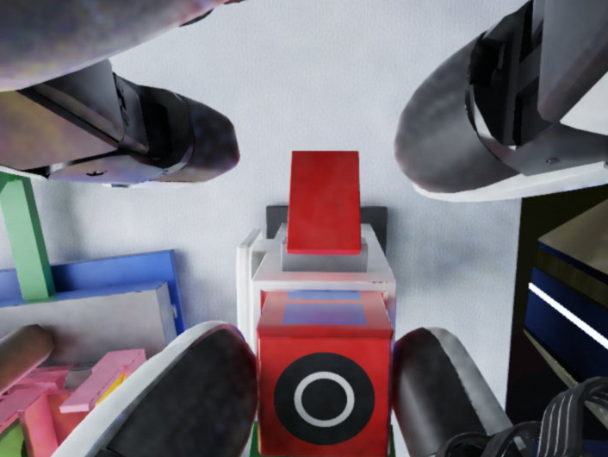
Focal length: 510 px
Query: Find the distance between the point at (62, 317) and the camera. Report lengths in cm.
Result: ~21.6cm
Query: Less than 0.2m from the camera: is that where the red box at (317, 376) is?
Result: yes
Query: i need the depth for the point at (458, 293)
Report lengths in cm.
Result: ~22.8cm
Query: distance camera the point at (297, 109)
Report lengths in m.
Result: ~0.217m
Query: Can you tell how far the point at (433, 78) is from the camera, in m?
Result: ~0.102m
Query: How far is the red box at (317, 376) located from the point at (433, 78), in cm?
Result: ~6.6cm
